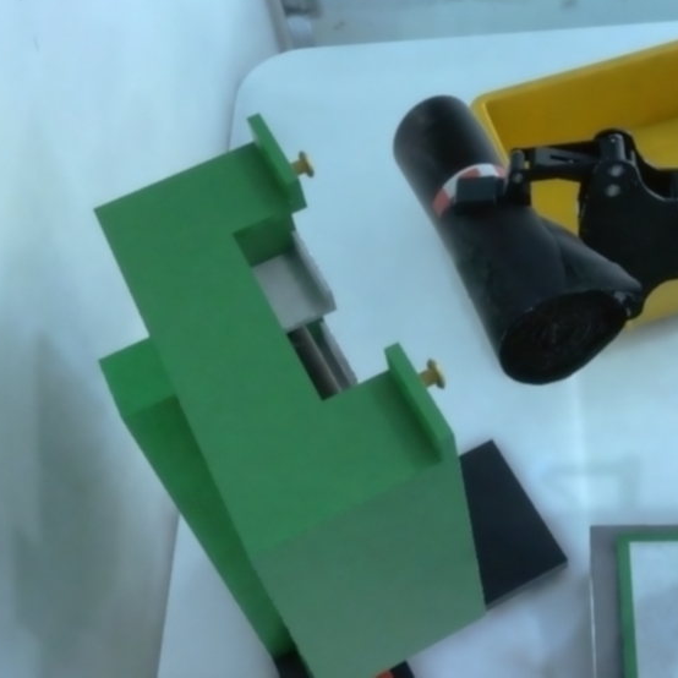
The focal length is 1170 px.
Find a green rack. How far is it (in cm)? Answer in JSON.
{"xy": [310, 529], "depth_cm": 39.7}
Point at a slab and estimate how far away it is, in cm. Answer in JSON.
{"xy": [605, 665], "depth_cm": 57.8}
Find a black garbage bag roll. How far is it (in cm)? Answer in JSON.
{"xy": [555, 278], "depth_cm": 47.0}
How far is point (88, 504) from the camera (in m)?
0.58
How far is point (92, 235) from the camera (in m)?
0.61
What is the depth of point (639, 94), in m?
0.83
